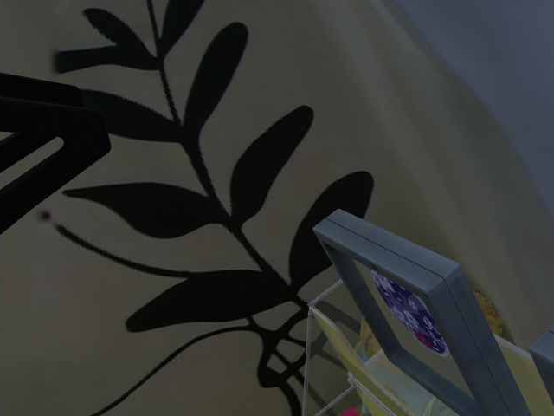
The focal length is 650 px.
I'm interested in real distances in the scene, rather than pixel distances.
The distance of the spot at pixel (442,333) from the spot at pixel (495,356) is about 3.0 cm.
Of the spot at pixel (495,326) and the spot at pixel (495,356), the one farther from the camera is the spot at pixel (495,326).
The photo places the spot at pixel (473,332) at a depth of 27.7 cm.
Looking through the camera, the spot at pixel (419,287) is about 26.7 cm away.
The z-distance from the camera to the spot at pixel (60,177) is 22.3 cm.
